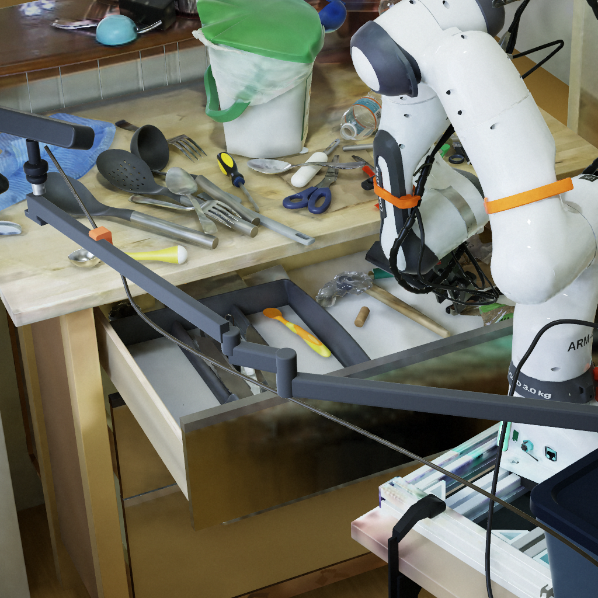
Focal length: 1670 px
- Can you measure the bucket at [260, 76] to pixel [576, 260]? A rough figure will do.
- about 0.8 meters
- Say how far the slotted spoon at [109, 164] is from pixel [437, 228]. A rough figure will do.
- about 0.7 meters
- depth from camera for the large spoon at [203, 240]
A rough figure will do.
- about 2.7 meters
- Tell me the distance from the viewpoint to the slotted spoon at [109, 164]. A rough figure will do.
- about 2.9 meters
